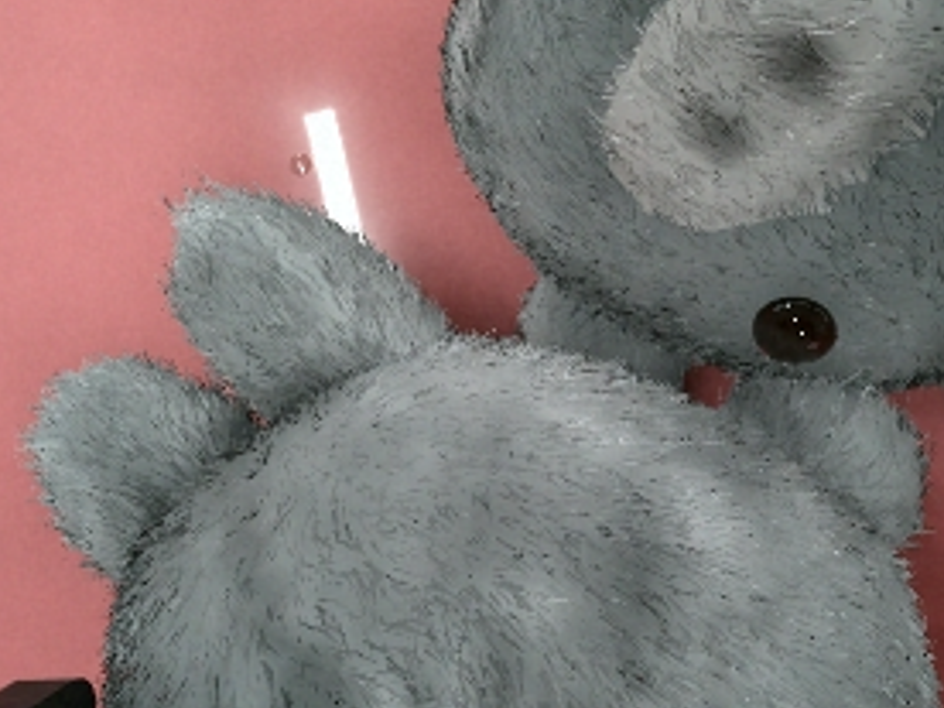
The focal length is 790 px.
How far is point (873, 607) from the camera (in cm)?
8.2
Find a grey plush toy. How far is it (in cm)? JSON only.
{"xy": [401, 572], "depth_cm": 6.8}
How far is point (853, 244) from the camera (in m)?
0.082
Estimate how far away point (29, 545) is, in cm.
13.4
